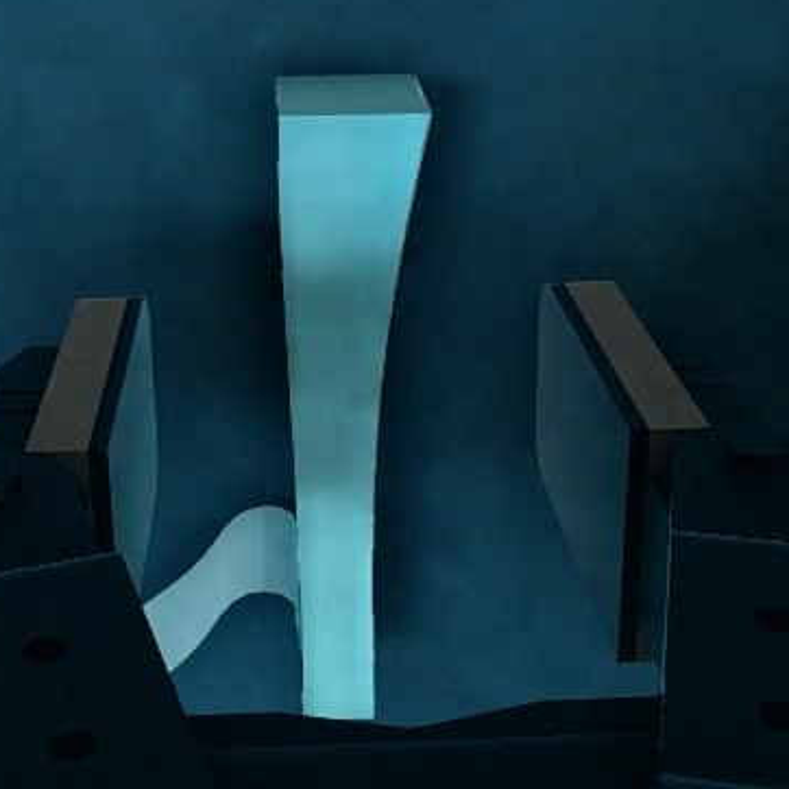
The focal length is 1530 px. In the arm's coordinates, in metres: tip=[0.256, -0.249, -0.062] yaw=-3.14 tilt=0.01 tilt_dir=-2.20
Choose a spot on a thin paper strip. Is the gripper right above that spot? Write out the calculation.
Thin paper strip: pixel (253, 541)
Where the gripper would land: (340, 338)
Offset right in the image ≈ -0.010 m
Offset up in the image ≈ -0.032 m
Image right, in the arm's axes = (cos(yaw), sin(yaw)) = (cos(-3.14), sin(-3.14)) = (-1.000, -0.002)
Image up, in the arm's axes = (-sin(yaw), cos(yaw)) = (0.002, -1.000)
Move = offset right * image right + offset up * image up = -0.010 * (-1.000, -0.002) + (-0.032) * (0.002, -1.000) = (0.010, 0.032) m
Target = tip + move = (0.256, -0.249) + (0.010, 0.032) = (0.266, -0.217) m
Length of the move = sqrt(0.010^2 + 0.032^2) = 0.034 m
Lined up (within 0.02 m)? 0.034 >= 0.02, so no
